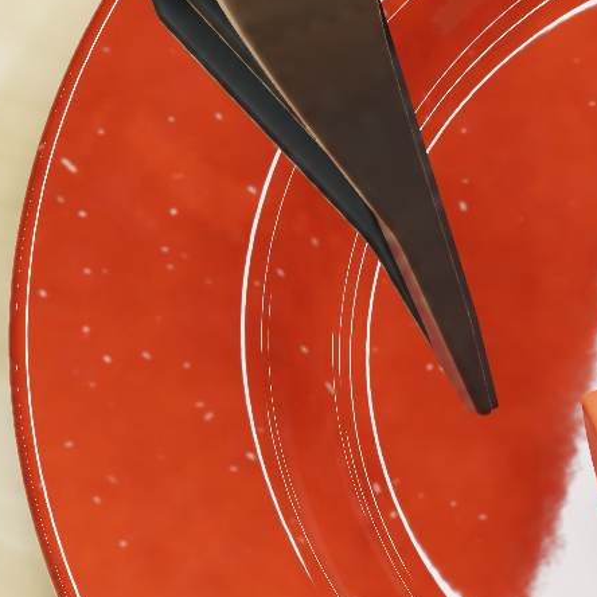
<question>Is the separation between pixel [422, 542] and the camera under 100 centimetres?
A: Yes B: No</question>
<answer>A</answer>
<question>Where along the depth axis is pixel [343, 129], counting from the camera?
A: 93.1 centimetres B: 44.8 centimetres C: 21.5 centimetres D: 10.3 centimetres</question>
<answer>B</answer>
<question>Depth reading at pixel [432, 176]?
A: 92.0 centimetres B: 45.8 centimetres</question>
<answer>B</answer>
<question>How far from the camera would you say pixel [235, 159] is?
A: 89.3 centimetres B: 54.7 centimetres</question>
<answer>B</answer>
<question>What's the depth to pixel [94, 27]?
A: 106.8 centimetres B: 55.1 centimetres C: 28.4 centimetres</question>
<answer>B</answer>
